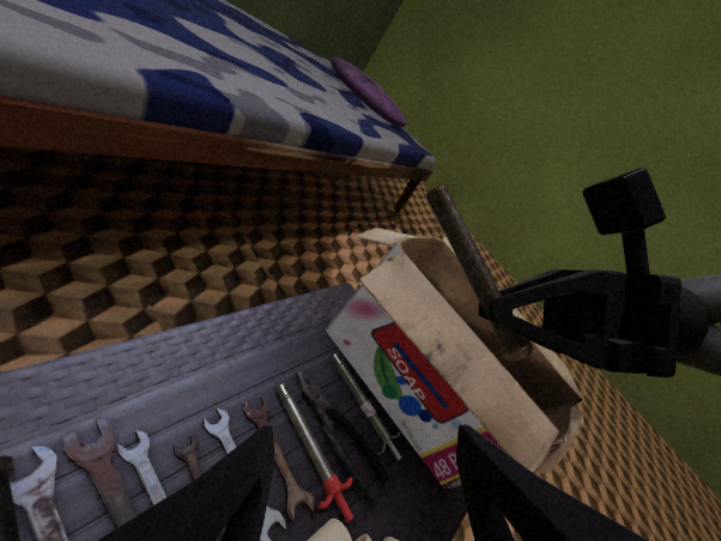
Prompt: Give the depth of the medium rusty brown spanner at (296, 492) relative to the camera. In centimeters, please. Return JSON.
Response: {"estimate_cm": 38.5}

Prompt: Give the depth of the small silver spanner at (134, 457) relative to the camera. In centimeters, please. Return JSON.
Response: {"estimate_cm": 32.7}

Prompt: Give the depth of the medium silver spanner at (226, 440) relative to the camera. In centimeters, please. Return JSON.
Response: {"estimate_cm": 38.1}

Prompt: Give the depth of the large brown grey spanner at (118, 496) relative to the camera. In centimeters, please. Return JSON.
Response: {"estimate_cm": 30.3}

Prompt: Give the depth of the spot at (51, 540) relative to the camera. In centimeters, please. Return JSON.
Response: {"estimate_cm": 26.5}

